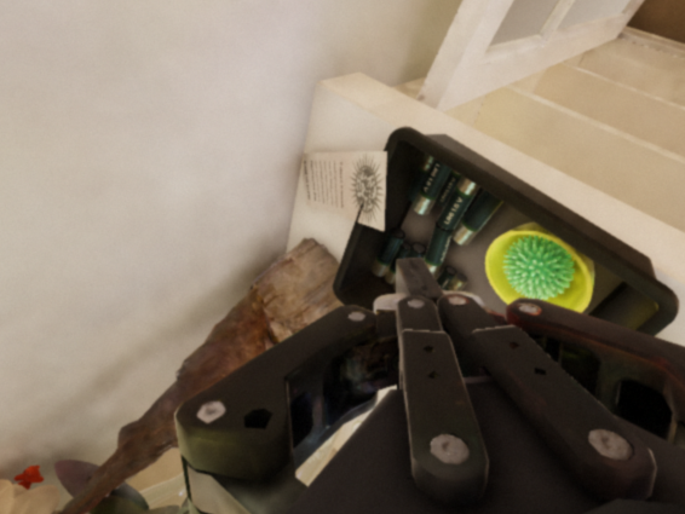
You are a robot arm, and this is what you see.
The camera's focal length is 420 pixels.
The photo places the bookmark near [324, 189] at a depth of 36.1 cm.
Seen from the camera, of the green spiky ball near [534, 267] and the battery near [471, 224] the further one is the battery.
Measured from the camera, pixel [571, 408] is 8.0 cm away.
